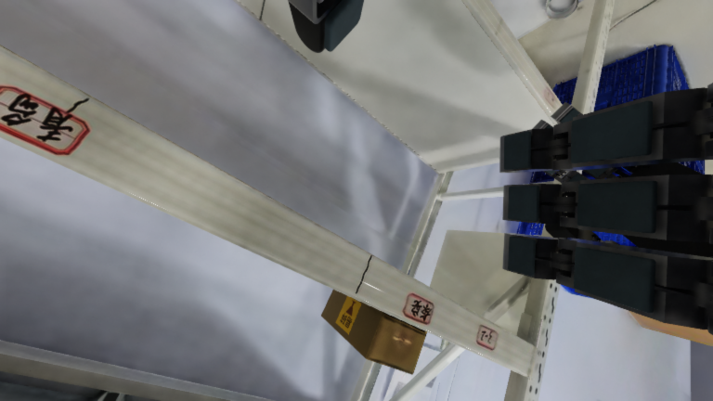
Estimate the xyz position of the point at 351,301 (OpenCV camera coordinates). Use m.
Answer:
(-0.008, 0.148, 0.366)

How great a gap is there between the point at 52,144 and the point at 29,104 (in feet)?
0.091

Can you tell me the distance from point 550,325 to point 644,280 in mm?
471

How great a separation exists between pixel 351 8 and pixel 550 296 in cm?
57.7

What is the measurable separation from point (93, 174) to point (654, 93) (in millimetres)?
1596

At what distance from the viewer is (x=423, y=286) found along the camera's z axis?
1.037 feet

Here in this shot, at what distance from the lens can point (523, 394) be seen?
41.2 centimetres

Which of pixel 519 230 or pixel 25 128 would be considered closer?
pixel 25 128

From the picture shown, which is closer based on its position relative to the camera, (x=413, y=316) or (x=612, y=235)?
(x=413, y=316)

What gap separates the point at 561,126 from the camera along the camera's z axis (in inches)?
5.58

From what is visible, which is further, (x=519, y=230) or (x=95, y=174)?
(x=519, y=230)

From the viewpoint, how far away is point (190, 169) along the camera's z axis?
8.07 inches

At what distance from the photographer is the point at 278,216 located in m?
0.236

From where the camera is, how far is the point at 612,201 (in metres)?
0.117

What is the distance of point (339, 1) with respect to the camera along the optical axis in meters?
0.090

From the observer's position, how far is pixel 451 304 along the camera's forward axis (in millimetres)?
338

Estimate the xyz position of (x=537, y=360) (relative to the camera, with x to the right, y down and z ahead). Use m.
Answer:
(0.313, 0.278, 0.432)

